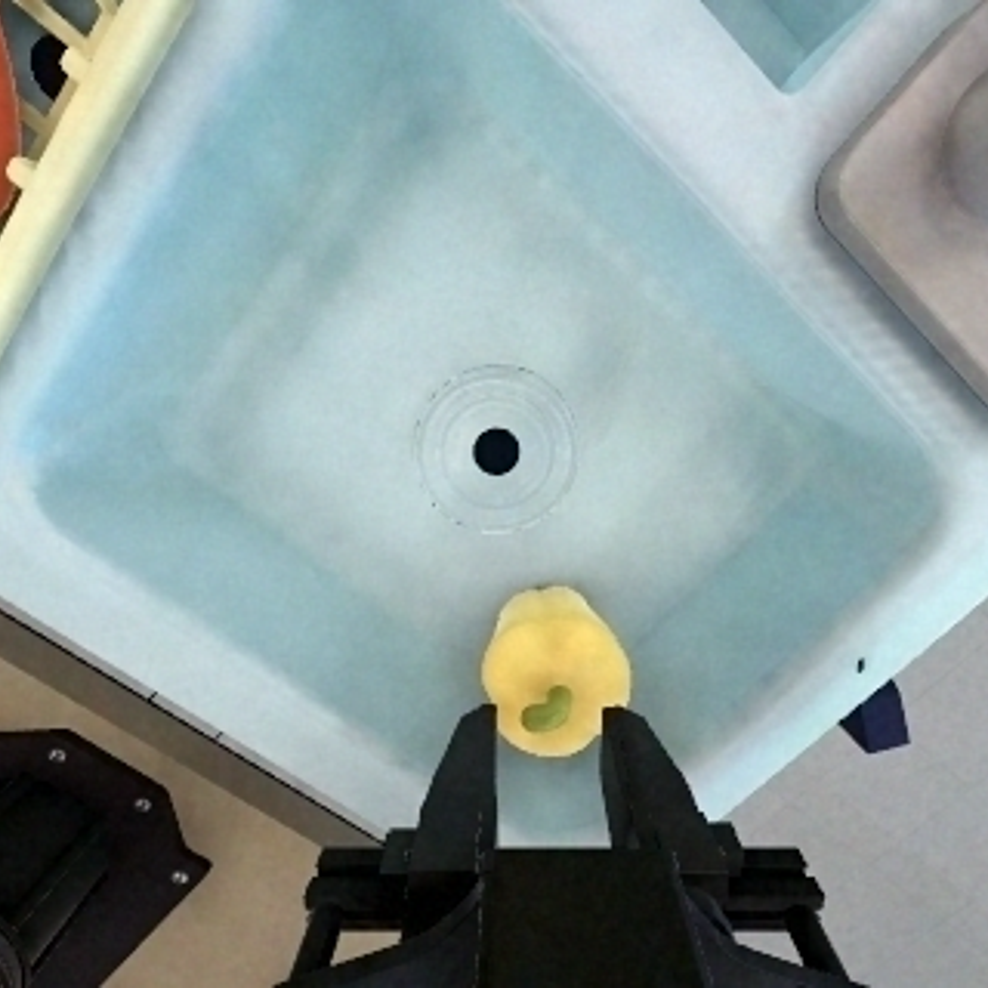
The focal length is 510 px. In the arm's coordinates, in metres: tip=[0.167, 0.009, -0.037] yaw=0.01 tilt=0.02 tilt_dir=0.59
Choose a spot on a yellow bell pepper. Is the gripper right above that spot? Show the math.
Yellow bell pepper: at (557, 714)
Where the gripper would land: (548, 727)
Error right in the picture ≈ 0.003 m
Error up in the picture ≈ 0.003 m
Picture right, in the arm's axes = (cos(yaw), sin(yaw)) = (cos(0.01), sin(0.01)) = (1.000, 0.010)
Picture up, in the arm's axes = (-sin(yaw), cos(yaw)) = (-0.010, 1.000)
Move = error right · picture right + error up · picture up = 0.003 · (1.000, 0.010) + 0.003 · (-0.010, 1.000) = (0.003, 0.003) m
New position = tip + move = (0.167, 0.009) + (0.003, 0.003) = (0.170, 0.012) m
Length of the move = √(0.003² + 0.003²) = 0.004 m
Lined up (within 0.02 m)? 0.004 < 0.02, so yes
